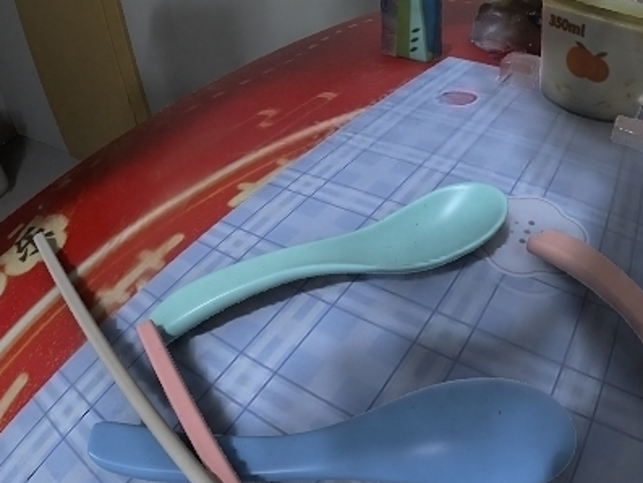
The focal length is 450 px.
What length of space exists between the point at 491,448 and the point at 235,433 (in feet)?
0.261

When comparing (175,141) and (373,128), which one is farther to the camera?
(175,141)

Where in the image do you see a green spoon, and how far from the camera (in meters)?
[376, 250], 0.183 meters

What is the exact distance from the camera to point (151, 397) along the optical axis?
0.148 metres

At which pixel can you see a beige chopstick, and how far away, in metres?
[154, 418], 0.122 metres

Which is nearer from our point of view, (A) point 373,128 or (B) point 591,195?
(B) point 591,195

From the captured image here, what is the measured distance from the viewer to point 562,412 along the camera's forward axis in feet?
0.384

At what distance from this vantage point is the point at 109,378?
156mm

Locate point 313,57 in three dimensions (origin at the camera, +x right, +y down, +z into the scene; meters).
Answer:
(-0.011, -0.172, 0.399)

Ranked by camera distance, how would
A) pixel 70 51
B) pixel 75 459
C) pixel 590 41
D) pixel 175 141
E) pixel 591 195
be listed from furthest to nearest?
pixel 70 51 > pixel 175 141 > pixel 590 41 > pixel 591 195 > pixel 75 459

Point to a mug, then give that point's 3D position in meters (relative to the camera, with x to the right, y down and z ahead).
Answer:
(580, 28), at (0.159, -0.142, 0.234)

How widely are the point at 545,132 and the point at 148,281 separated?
24.6 centimetres

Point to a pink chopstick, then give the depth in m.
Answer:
(211,454), 0.114 m

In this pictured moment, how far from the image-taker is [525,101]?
29.5cm

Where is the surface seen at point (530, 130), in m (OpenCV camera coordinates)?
(0.131, -0.074, 0.261)

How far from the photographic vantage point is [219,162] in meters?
0.266

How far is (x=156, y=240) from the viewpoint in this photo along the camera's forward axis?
0.216m

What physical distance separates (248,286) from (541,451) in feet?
0.359

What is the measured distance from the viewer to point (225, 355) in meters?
0.158

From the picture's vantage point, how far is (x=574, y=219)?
193mm

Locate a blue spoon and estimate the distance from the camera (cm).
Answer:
[446,436], 10.4 cm

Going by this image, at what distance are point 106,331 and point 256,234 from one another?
0.081m
